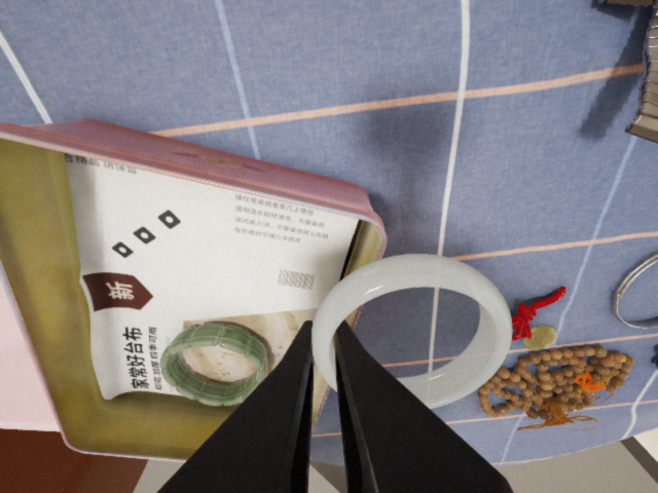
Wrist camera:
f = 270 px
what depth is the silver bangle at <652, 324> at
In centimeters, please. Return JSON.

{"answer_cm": 19.1}

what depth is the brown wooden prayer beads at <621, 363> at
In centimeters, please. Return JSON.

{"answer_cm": 20.8}

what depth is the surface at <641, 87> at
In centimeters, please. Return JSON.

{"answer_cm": 10.1}

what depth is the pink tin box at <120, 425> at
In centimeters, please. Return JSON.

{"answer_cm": 19.1}

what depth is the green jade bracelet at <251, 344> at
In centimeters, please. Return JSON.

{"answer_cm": 17.8}

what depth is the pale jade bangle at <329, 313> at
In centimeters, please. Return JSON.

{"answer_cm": 9.2}

